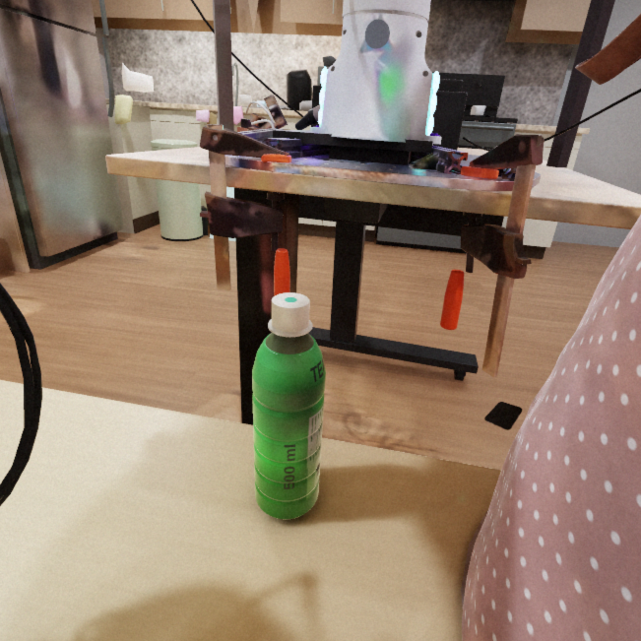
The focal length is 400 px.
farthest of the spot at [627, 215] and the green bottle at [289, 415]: The spot at [627, 215]
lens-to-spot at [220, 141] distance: 465 millimeters
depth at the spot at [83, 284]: 1960 millimeters
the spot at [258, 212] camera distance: 513 millimeters
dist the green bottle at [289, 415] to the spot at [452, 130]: 786 millimeters
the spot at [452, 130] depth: 852 millimeters
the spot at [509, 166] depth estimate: 412 millimeters
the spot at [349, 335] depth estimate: 1399 millimeters
